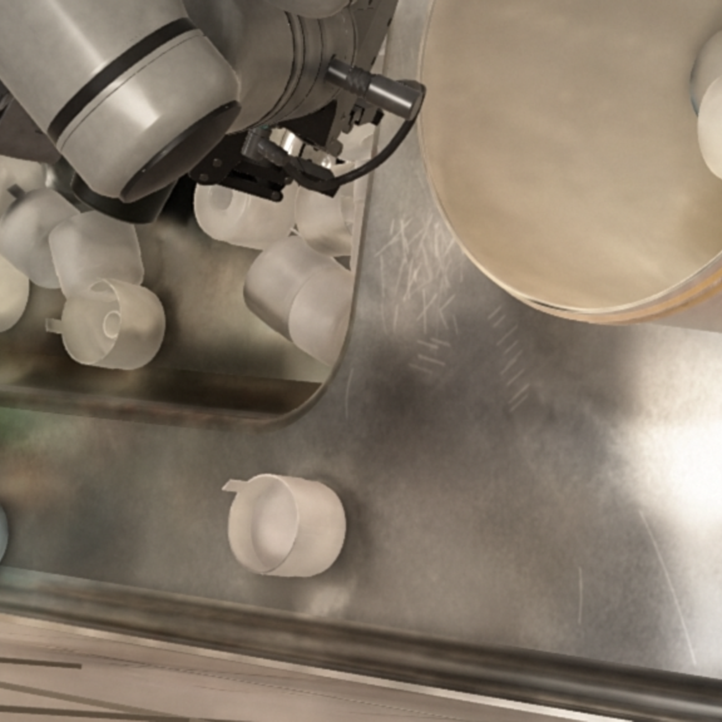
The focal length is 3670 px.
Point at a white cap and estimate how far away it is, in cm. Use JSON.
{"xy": [104, 339], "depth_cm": 227.3}
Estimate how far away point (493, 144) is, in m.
1.622
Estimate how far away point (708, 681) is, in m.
1.789
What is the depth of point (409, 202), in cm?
196.4
